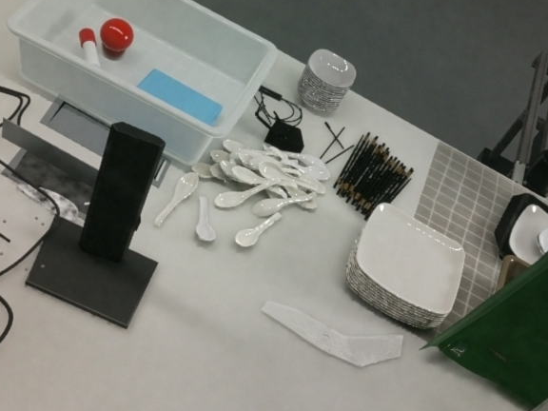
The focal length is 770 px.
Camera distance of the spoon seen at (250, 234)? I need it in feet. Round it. 5 feet.
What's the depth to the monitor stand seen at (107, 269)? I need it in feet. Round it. 5 feet.
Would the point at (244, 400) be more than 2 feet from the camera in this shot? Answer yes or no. Yes.
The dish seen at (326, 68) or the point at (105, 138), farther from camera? The dish seen at (326, 68).
